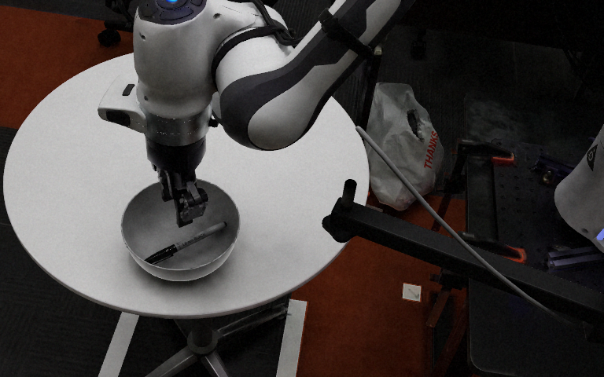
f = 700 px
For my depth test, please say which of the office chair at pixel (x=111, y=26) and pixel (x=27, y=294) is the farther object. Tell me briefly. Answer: The office chair at pixel (x=111, y=26) is more distant.
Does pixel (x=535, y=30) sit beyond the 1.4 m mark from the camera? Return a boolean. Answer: True
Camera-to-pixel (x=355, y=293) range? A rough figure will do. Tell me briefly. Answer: Approximately 1.9 m.
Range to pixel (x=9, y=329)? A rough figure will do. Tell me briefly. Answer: Depth: 1.8 m.
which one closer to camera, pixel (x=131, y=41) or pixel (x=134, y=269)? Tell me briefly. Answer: pixel (x=134, y=269)
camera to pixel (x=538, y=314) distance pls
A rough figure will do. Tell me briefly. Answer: 1.0 m.
